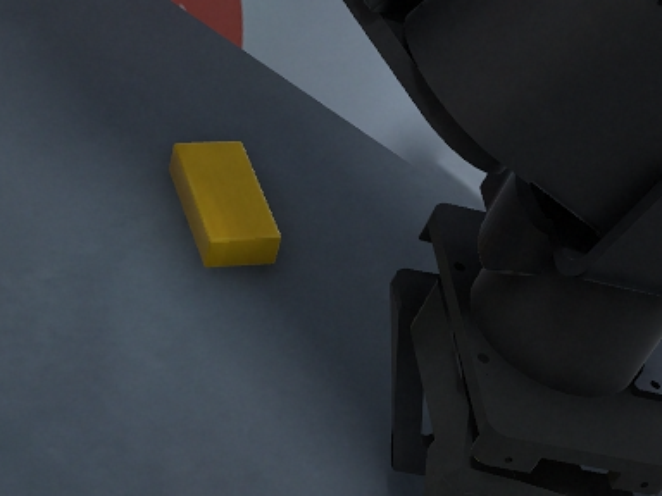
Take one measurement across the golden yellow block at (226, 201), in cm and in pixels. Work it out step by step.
Real span ≈ 3.3 cm
Edges: (186, 217), (261, 189)
Apparent span = √((261 - 186)² + (217 - 189)²) = 80 px
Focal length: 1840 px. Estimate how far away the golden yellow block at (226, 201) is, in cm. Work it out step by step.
Depth = focal length · real span / apparent span = 1840 · 3.3 / 80 = 75.9 cm
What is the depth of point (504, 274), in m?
0.547
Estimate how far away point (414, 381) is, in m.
0.623
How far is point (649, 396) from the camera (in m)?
0.561
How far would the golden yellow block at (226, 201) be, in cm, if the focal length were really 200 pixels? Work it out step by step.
Depth = focal length · real span / apparent span = 200 · 3.3 / 80 = 8.2 cm
